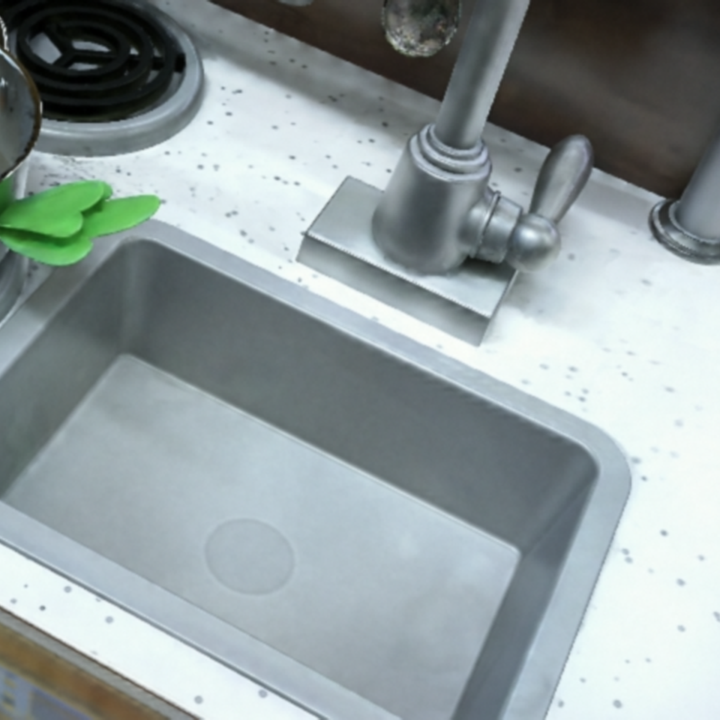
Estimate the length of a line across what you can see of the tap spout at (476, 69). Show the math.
Actual span ≈ 1.9 cm
Edge pixels: (456, 61), (500, 78)
Span in the image = √((500 - 456)² + (78 - 61)²) = 47 px
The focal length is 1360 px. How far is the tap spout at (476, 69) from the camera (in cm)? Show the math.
Depth = focal length × actual span / span in the image = 1360 × 1.9 / 47 = 55.0 cm
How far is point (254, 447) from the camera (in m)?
0.622
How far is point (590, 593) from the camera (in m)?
0.510
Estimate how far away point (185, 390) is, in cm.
63.9
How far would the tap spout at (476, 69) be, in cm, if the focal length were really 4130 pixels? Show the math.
Depth = focal length × actual span / span in the image = 4130 × 1.9 / 47 = 167.0 cm
